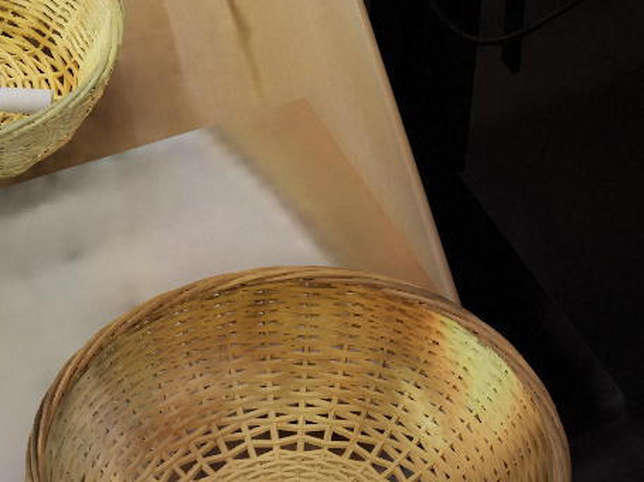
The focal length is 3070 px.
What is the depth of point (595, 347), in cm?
253.0
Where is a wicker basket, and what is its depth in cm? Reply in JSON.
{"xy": [37, 140], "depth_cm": 140.4}
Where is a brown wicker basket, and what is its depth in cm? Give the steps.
Position in the image: (521, 431)
Edges: (58, 373), (536, 373)
Size in the image = 536 - 58 = 478 px
Actual size ~ 20.1 cm
Distance = focal length * actual size / size in the image = 3070 * 20.1 / 478 = 129.1 cm
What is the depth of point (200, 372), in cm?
133.6
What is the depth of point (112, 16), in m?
1.430
